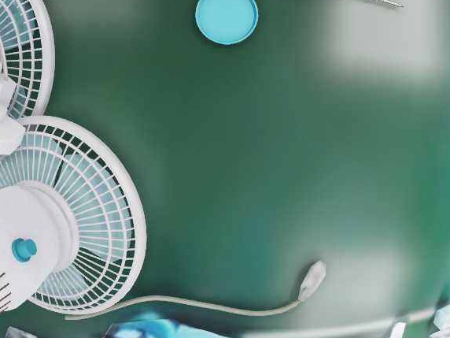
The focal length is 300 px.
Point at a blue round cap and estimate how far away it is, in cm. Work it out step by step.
Pixel: (239, 15)
Edge pixels: (195, 14), (258, 14)
Span in pixels = 258 − 195 = 63 px
Physical span ≈ 5.9 cm
Distance from the camera = focal length × physical span ÷ span in pixels = 300 × 5.9 ÷ 63 = 28.1 cm
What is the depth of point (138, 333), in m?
0.299
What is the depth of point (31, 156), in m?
0.271
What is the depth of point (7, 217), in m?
0.189
